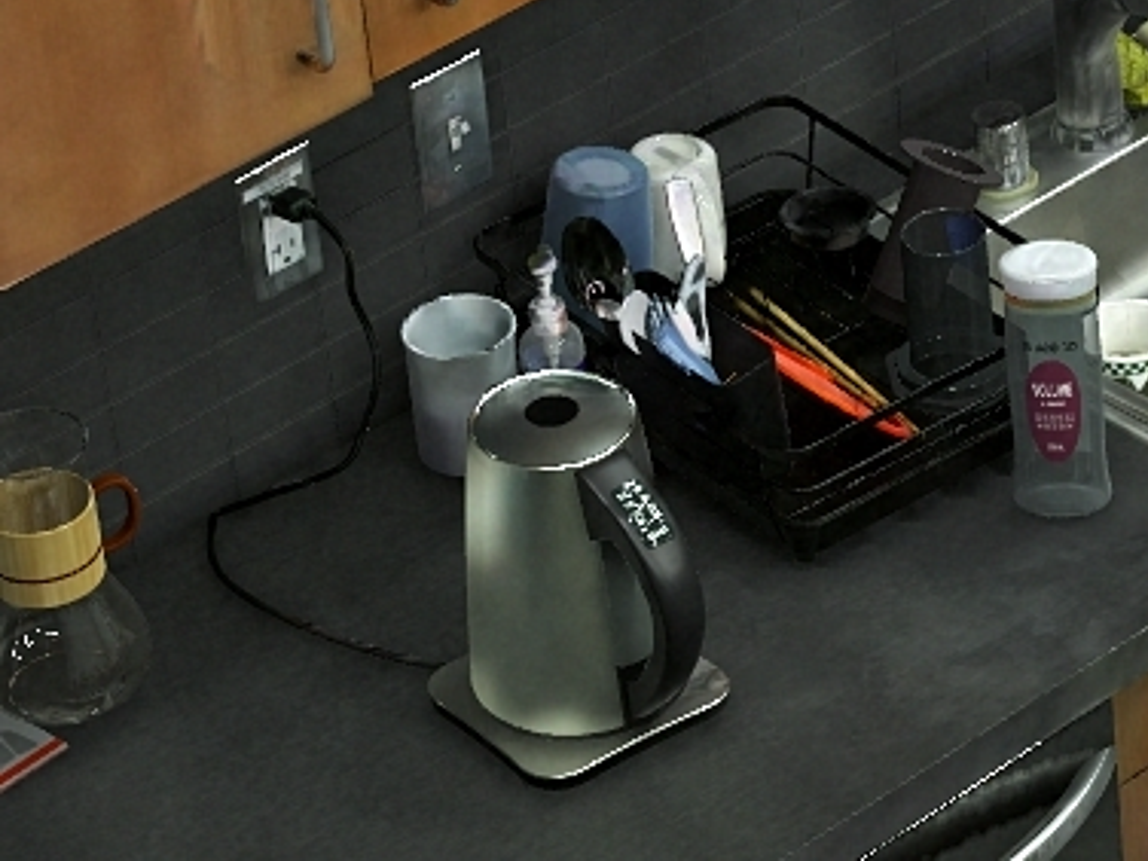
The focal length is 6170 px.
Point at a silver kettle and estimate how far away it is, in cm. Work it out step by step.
Pixel: (581, 523)
Endpoints: (586, 372), (586, 741)
Apparent size = 741 - 372 = 369 px
Actual size ≈ 25.6 cm
Distance = focal length · actual size / apparent size = 6170 · 25.6 / 369 = 428.1 cm
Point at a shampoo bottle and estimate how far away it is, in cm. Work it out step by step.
Pixel: (1054, 422)
Endpoints: (1010, 406), (1102, 400)
Apparent size = √((1102 - 1010)² + (406 - 400)²) = 92 px
Actual size ≈ 6.6 cm
Distance = focal length · actual size / apparent size = 6170 · 6.6 / 92 = 442.6 cm
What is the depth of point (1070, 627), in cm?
436.7
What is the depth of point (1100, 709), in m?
4.360
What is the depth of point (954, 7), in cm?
492.6
